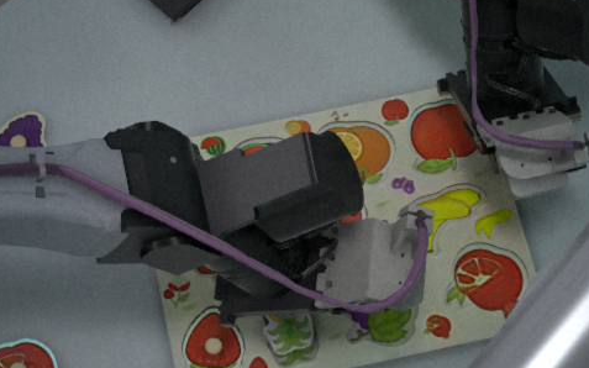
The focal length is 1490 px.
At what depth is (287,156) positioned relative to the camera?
938 millimetres

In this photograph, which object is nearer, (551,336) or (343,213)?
(551,336)

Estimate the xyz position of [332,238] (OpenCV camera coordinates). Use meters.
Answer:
(0.026, 0.038, 1.031)

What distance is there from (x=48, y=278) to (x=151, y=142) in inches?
12.44

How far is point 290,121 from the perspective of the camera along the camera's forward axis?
4.068 ft

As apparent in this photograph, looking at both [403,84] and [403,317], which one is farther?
[403,84]

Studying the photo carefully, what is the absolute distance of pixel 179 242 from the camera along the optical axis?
910 millimetres

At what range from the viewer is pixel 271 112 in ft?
4.10

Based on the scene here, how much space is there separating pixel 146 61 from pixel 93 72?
0.05 metres

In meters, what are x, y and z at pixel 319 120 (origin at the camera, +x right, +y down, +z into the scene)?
(0.021, -0.053, 1.240)

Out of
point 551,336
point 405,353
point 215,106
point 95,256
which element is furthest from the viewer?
point 215,106

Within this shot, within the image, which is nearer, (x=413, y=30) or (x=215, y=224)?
(x=215, y=224)

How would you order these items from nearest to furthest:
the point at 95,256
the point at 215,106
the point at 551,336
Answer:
the point at 551,336 → the point at 95,256 → the point at 215,106

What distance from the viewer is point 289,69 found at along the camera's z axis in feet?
4.15

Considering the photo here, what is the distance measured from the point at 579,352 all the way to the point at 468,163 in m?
1.01

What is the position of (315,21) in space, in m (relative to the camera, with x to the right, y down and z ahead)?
(0.018, -0.140, 1.281)

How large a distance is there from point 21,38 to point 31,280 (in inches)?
8.60

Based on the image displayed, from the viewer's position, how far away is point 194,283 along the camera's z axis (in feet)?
3.89

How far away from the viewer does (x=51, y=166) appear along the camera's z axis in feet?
2.83

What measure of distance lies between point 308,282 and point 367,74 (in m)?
0.28

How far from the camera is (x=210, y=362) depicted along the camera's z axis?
116.1 centimetres

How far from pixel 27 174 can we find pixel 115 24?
17.31 inches

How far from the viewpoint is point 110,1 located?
4.225 feet
